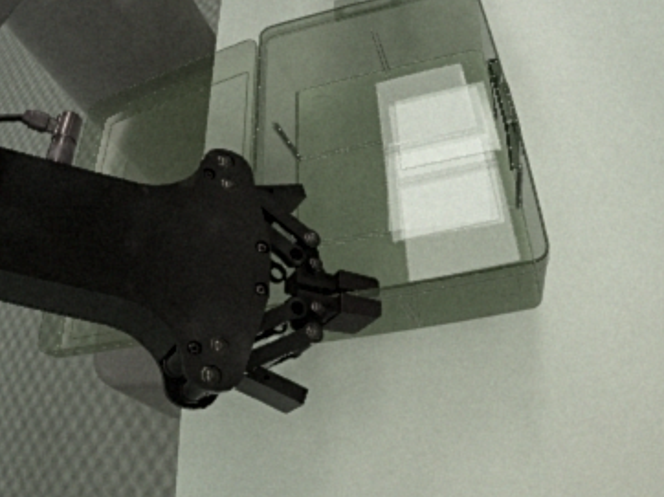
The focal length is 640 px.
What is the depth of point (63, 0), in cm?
51.4
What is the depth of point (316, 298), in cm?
22.4
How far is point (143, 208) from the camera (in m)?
0.206
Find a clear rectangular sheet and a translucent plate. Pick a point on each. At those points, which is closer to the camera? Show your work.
Clear rectangular sheet: pixel (455, 208), depth ≈ 27.0 cm
Translucent plate: pixel (431, 121), depth ≈ 30.4 cm
Compare the depths: 27.0 < 30.4
Closer to the camera: clear rectangular sheet
